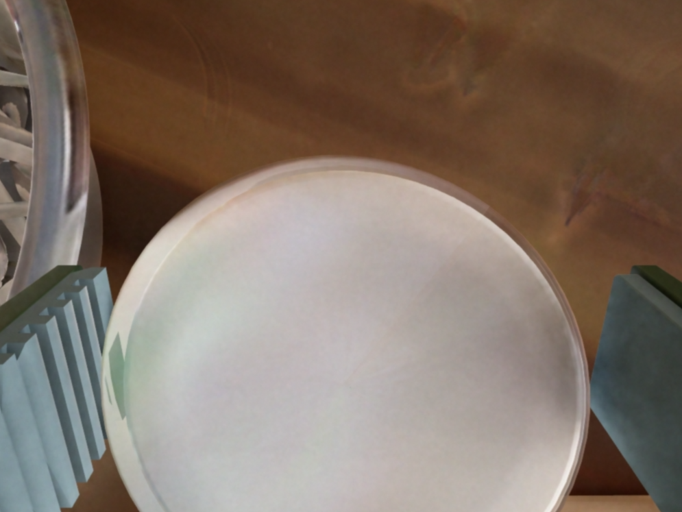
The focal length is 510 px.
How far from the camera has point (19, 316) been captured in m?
0.06

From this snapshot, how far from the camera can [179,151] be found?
10.55 inches

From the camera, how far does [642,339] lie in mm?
66

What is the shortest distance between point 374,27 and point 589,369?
8.19 inches

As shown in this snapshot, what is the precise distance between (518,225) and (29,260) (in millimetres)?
213

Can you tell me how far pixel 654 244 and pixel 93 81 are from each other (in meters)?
0.30

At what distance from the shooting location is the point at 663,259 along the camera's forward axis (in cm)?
25.8

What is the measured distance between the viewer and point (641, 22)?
0.28 metres

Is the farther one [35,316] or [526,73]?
[526,73]

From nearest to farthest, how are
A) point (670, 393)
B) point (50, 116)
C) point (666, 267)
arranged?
point (670, 393) → point (50, 116) → point (666, 267)

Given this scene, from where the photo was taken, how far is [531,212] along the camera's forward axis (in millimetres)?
262

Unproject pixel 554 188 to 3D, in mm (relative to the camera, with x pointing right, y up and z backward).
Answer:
(110, 35, -263)

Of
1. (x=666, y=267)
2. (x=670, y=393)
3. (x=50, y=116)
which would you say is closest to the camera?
(x=670, y=393)

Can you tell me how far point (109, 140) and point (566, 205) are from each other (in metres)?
0.24

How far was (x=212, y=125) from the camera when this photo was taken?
0.885ft

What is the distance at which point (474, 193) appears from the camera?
0.26m

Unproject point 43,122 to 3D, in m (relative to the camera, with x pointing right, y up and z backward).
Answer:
(-0.083, 0.037, -0.144)

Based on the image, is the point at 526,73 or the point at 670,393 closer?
the point at 670,393

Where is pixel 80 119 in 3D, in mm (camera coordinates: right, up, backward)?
(-73, 38, -145)

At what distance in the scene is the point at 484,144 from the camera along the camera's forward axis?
0.27m

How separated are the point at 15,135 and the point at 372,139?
167 mm

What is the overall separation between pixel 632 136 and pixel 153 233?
0.25 metres

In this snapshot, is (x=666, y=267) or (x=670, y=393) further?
(x=666, y=267)
